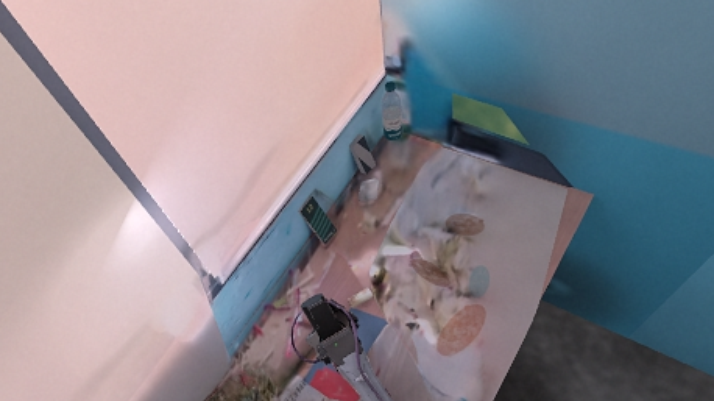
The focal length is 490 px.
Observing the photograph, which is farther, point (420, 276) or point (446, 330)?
point (420, 276)

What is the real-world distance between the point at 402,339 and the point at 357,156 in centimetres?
58.4

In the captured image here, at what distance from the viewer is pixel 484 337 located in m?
1.308

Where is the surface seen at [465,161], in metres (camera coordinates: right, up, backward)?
(0.336, 0.121, -1.643)

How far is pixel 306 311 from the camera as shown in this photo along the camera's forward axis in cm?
104.4

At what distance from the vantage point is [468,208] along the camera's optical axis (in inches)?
60.62

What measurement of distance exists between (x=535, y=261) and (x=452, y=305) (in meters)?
0.255

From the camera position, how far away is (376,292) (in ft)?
4.615

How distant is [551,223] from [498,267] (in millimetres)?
204

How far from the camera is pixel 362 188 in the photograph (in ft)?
5.265

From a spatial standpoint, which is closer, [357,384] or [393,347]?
[357,384]

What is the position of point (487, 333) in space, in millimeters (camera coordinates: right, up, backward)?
(331, -344, -1315)

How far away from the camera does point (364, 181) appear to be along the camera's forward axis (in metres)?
1.619

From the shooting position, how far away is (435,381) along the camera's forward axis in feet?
4.108

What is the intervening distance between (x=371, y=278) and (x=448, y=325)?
24.3 centimetres

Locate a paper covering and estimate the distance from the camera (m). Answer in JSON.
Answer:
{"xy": [459, 306], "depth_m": 1.362}

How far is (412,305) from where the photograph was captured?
4.514ft
